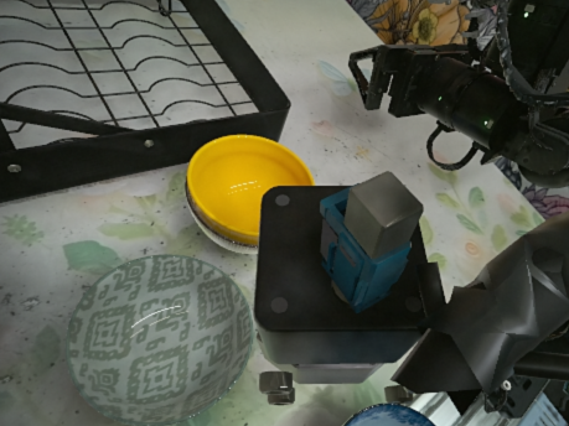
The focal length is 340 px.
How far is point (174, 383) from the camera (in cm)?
25.5
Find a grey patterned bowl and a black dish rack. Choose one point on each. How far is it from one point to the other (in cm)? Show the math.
Grey patterned bowl: at (134, 370), depth ≈ 25.1 cm
Black dish rack: at (67, 171), depth ≈ 27.3 cm
Difference across the image ≈ 16.8 cm
Depth difference = 27.3 − 25.1 = 2.2 cm
Straight-line distance = √(difference across the image² + depth difference²) = √(16.8² + 2.2²) = 16.9 cm
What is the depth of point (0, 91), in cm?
33.7
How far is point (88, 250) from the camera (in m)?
0.29
